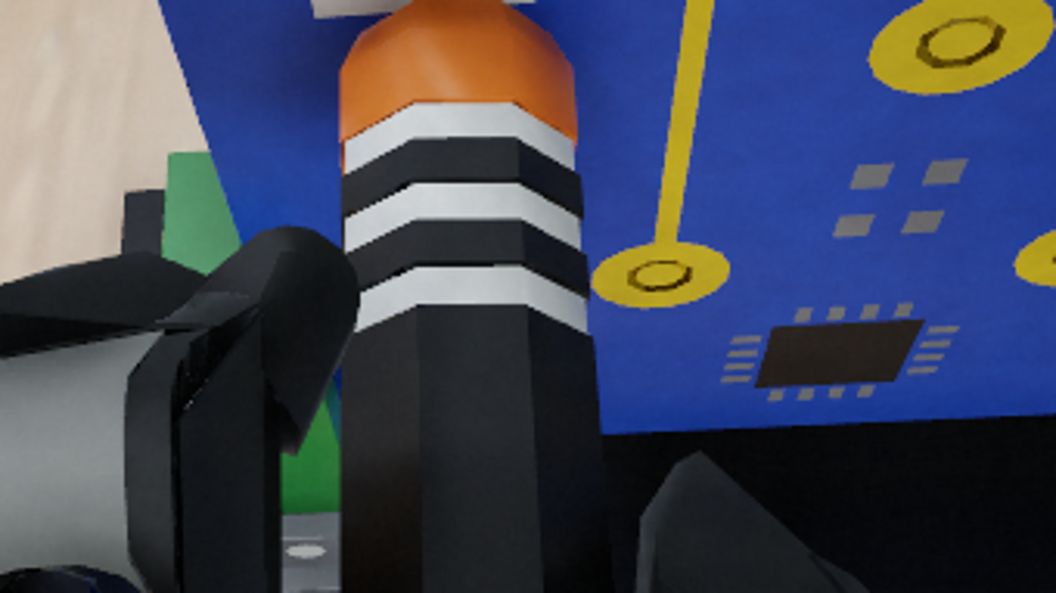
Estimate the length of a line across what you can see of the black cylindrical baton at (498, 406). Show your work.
Actual size ≈ 2.2 cm
Opposite edges: (341, 406), (599, 406)
Apparent size = 599 - 341 = 258 px
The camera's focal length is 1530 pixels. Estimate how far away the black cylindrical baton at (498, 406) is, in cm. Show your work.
Distance from the camera = focal length * actual size / apparent size = 1530 * 2.2 / 258 = 13.0 cm
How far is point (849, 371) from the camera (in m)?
0.22
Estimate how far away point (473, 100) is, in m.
0.14
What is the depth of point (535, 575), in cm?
11.7
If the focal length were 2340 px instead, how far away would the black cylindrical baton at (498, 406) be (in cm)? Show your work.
Distance from the camera = focal length * actual size / apparent size = 2340 * 2.2 / 258 = 20.0 cm
